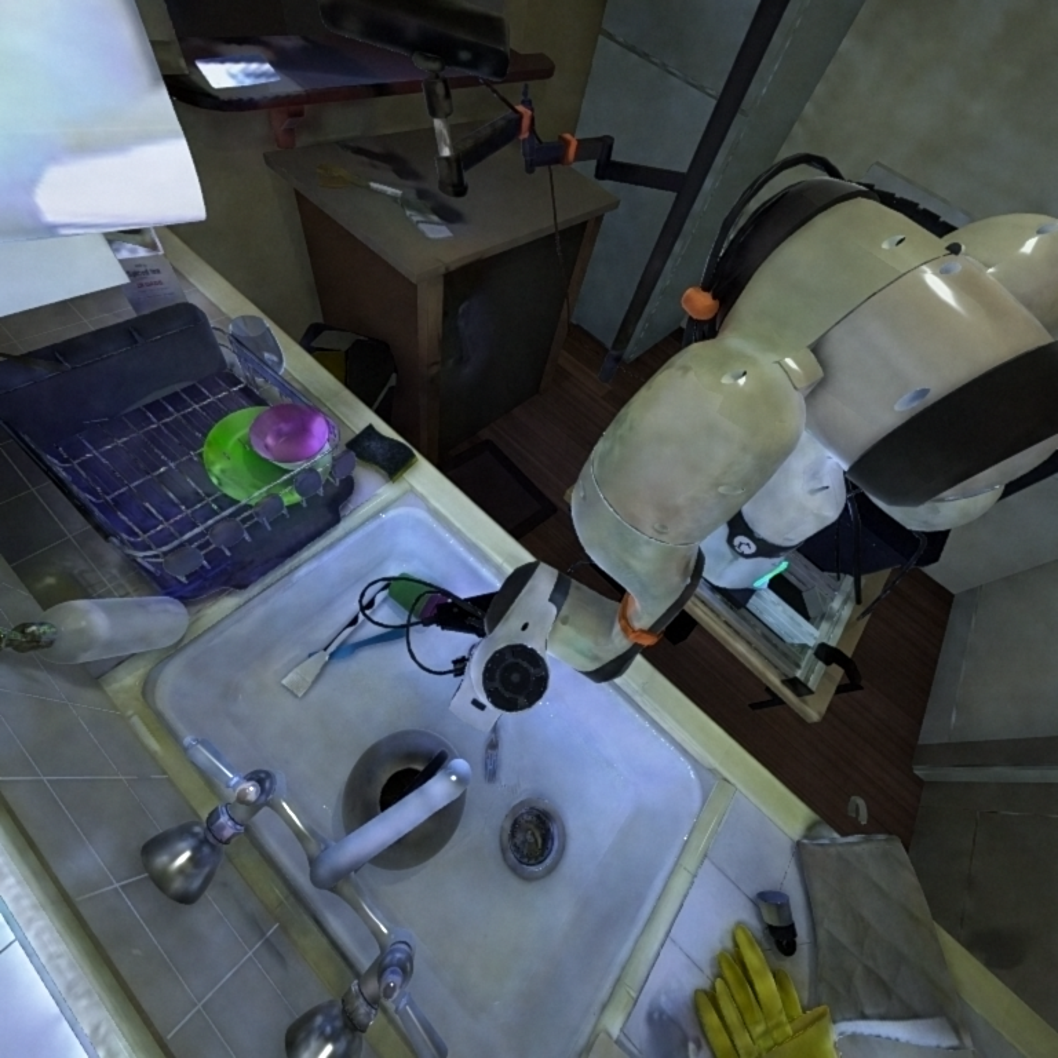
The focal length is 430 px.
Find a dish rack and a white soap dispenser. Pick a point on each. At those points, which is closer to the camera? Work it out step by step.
Dish rack: pixel (236, 546), depth ≈ 67.4 cm
White soap dispenser: pixel (156, 617), depth ≈ 54.7 cm
Depths: 54.7 < 67.4
Closer to the camera: white soap dispenser
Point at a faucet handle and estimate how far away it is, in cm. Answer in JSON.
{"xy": [431, 1042], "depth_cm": 34.0}
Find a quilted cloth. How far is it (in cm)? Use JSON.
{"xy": [845, 880], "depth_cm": 60.3}
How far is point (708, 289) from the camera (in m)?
0.278
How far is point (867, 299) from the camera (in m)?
0.227
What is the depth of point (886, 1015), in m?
0.553
